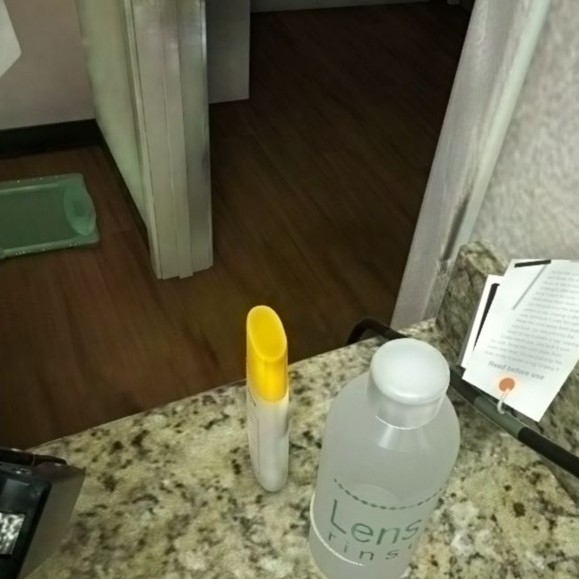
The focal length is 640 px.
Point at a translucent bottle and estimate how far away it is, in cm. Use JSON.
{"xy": [405, 480], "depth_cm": 24.8}
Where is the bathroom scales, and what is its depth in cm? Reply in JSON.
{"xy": [15, 217], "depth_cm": 165.5}
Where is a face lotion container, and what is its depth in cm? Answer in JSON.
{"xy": [274, 461], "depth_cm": 33.8}
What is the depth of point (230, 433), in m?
0.388
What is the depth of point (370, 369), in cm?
23.8
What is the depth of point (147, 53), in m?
1.199
